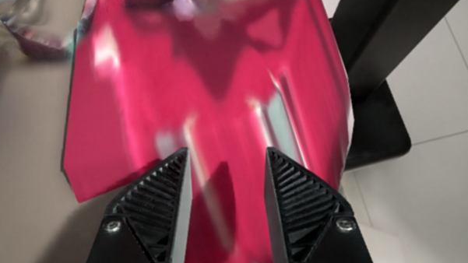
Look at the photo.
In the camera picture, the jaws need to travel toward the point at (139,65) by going up.
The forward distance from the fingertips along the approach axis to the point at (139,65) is 4 cm.
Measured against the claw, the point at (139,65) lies left.
